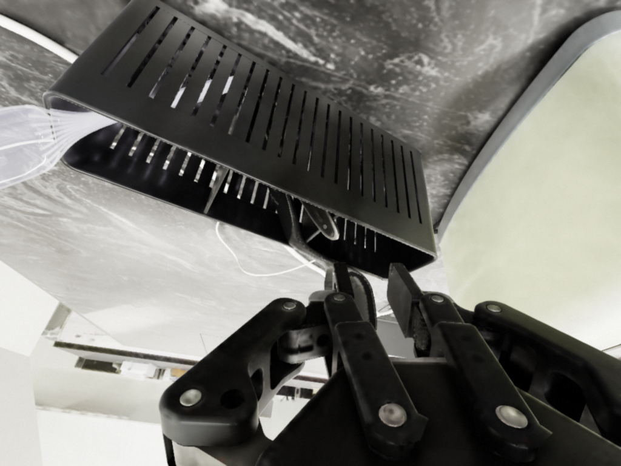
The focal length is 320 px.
(1) up or down, tool frame, gripper line to the black cutlery holder at pixel (96,81), how far
A rough figure will do. Spell it out.
Solution: Ten centimetres up
(2) How much more forward travel do the fingers need to be level with point (424,246)? A rough figure will do. Spell it out.
Solution: Six centimetres
(3) Which way and how far, on each of its three axes, should the hand travel to reach the black spoon at pixel (283,209)? A rough figure will do. Spell it out.
Solution: Five centimetres to the left, two centimetres up, eight centimetres forward
(4) How big is the sideways gap from the hand to the black cutlery holder at pixel (96,81), and which way? A rough figure will do. Spell it out.
Solution: Fourteen centimetres to the left
(5) Point (427,97) is on the left or the right of the end effector?
Solution: Right
(6) how far ahead of the gripper tips is point (503,267) along its axis
A rough figure will do. Spell it out.
Solution: Seven centimetres
